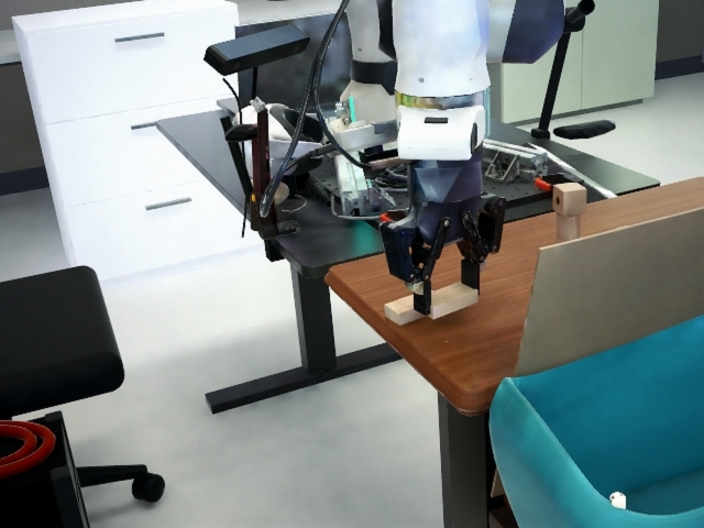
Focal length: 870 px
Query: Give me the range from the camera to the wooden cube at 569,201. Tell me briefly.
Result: 98.8cm from the camera.
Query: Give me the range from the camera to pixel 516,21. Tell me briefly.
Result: 82.5cm from the camera.
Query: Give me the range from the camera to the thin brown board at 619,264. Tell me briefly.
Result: 72.3cm from the camera.
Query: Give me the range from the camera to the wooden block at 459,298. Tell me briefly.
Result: 88.8cm from the camera.
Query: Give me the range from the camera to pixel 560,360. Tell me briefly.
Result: 76.5cm from the camera.
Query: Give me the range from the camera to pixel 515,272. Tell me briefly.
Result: 101.2cm from the camera.
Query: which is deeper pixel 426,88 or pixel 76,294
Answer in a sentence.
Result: Pixel 76,294 is further.
